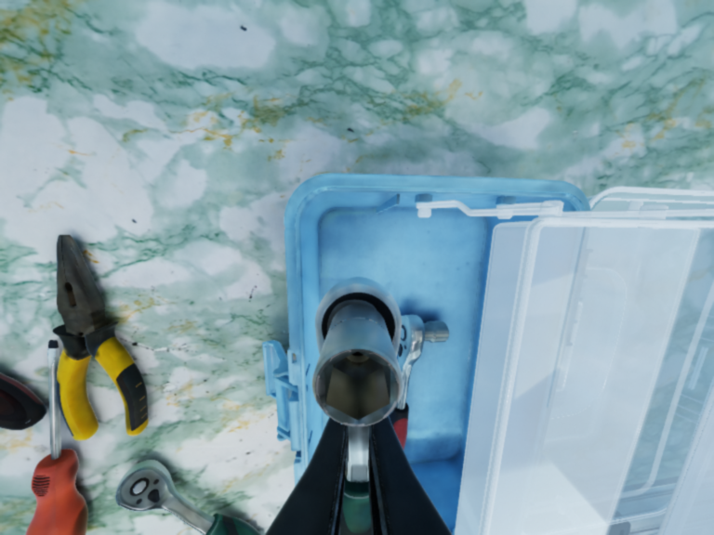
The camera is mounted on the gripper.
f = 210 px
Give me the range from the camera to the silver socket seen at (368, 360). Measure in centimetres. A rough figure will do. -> 5 cm.
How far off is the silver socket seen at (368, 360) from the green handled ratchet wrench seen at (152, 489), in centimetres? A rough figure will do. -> 27 cm.
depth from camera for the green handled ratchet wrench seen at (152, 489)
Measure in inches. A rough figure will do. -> 7 in.
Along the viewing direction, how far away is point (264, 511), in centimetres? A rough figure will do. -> 22 cm.
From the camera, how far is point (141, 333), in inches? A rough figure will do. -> 7 in.
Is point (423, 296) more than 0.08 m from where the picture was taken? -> Yep.
